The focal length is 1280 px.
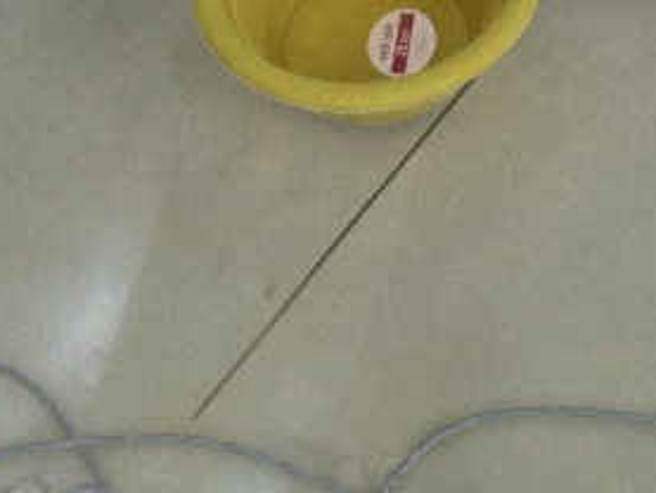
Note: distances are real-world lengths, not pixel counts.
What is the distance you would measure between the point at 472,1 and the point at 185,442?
481 millimetres

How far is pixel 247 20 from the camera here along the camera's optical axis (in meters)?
1.14

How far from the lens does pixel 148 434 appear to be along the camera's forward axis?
39.87 inches

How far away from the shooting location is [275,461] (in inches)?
38.89

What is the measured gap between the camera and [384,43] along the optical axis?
117.6 centimetres

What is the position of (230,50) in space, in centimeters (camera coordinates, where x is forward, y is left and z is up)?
(104.9, 7.9, 15.9)

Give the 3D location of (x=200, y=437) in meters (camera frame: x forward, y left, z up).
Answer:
(1.006, 0.101, -0.151)

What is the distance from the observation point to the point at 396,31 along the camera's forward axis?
3.876 ft

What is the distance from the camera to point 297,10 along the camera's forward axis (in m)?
1.21

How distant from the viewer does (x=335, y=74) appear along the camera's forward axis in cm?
116.7

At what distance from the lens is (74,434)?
1.02 metres

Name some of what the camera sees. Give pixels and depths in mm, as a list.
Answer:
- yellow basin (356,39): 1183 mm
